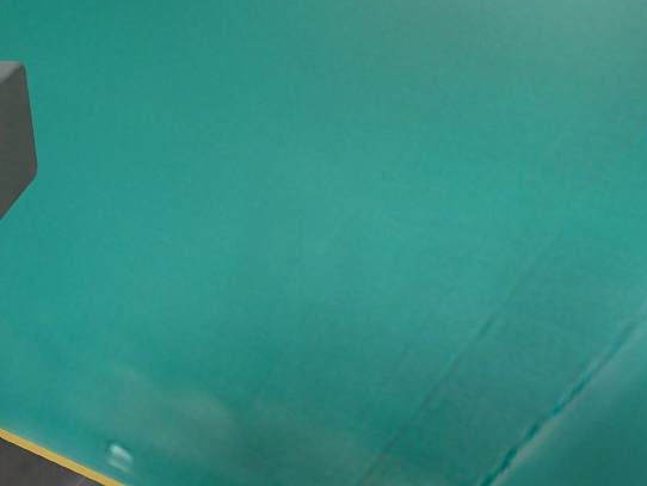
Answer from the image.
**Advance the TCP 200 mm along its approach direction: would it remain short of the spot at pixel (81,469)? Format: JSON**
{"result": false}

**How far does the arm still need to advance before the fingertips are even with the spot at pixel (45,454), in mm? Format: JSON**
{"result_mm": 139}

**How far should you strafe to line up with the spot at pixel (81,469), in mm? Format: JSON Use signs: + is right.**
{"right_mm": -100}

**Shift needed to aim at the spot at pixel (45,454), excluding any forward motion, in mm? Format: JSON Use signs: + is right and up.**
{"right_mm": -112, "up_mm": -174}

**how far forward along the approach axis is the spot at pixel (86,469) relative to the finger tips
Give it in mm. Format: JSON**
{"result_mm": 136}

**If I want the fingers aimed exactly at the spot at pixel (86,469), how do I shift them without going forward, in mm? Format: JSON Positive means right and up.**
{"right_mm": -98, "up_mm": -177}

